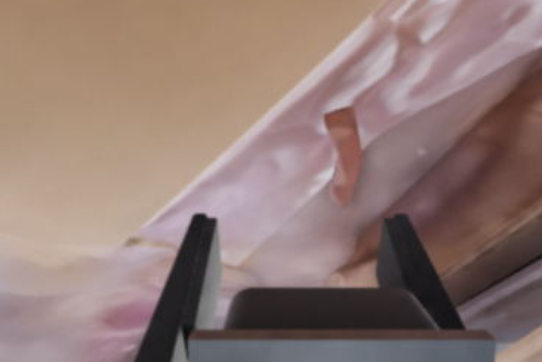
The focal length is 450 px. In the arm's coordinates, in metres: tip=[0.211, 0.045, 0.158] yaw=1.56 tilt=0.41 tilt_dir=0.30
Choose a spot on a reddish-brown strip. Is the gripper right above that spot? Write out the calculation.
Reddish-brown strip: at (342, 122)
Where the gripper would land: (262, 35)
Offset right in the picture ≈ 0.044 m
Offset up in the picture ≈ -0.065 m
Picture right, in the arm's axes = (cos(yaw), sin(yaw)) = (cos(1.56), sin(1.56)) = (0.011, 1.000)
Picture up, in the arm's axes = (-sin(yaw), cos(yaw)) = (-1.000, 0.011)
Move = offset right × picture right + offset up × picture up = 0.044 × (0.011, 1.000) + (-0.065) × (-1.000, 0.011) = (0.065, 0.043) m
Target = tip + move = (0.211, 0.045) + (0.065, 0.043) = (0.276, 0.088) m
Distance to move = √(0.065² + 0.043²) = 0.078 m
Lined up (within 0.02 m)? 0.078 ≥ 0.02, so no
